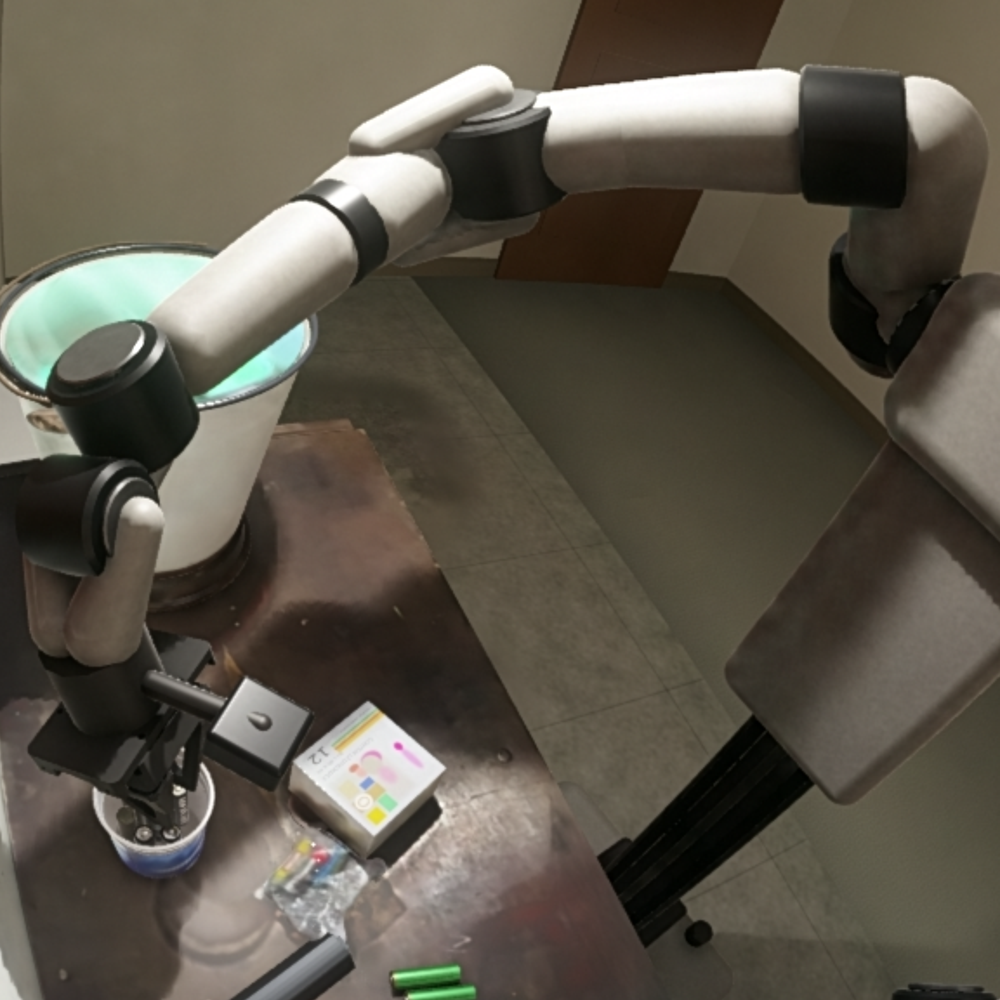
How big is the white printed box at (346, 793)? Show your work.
True size ≈ 10.1 cm
Edges: (313, 827), (406, 734)
Size in pixels = √((406 − 313)² + (827 − 734)²) = 132 px
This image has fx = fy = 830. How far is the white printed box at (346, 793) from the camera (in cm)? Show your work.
Depth = focal length × true size ÷ size in pixels = 830 × 10.1 ÷ 132 = 63.5 cm
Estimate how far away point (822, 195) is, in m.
0.405
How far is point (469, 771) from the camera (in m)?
0.673
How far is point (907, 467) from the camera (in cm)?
48.7
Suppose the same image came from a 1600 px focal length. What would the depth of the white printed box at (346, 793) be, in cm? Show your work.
Depth = focal length × true size ÷ size in pixels = 1600 × 10.1 ÷ 132 = 122.4 cm
